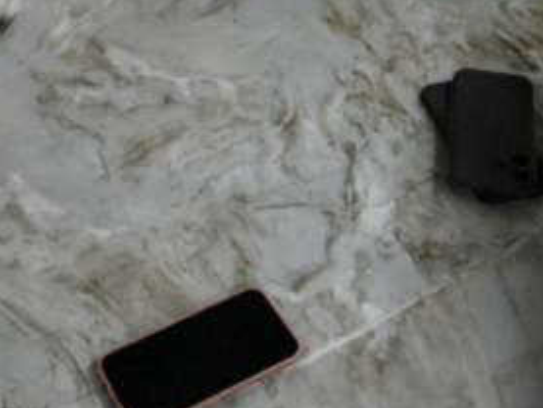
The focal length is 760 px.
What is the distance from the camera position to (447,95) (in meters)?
0.791

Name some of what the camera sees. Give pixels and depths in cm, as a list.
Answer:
- phone (230,359): 57.9 cm

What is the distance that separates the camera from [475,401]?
593 millimetres

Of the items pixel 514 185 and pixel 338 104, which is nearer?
pixel 514 185

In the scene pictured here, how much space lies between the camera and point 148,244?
65.1 centimetres

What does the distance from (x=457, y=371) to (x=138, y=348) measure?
249 millimetres

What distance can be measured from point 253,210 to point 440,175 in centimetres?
17.9

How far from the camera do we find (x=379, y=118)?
2.545 feet

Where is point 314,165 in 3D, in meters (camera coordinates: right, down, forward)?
(0.038, -0.034, 0.728)

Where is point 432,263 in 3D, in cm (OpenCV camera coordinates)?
(13.5, 5.3, 67.1)

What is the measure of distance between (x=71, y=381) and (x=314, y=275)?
0.221 metres

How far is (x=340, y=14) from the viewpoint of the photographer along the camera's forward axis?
870 millimetres

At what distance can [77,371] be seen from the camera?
56.8cm

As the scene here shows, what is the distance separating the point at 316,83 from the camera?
0.799 m

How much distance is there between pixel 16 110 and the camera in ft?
2.421

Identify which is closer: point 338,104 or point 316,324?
point 316,324

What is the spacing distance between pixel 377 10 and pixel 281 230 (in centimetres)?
32.4

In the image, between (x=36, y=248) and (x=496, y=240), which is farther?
(x=496, y=240)
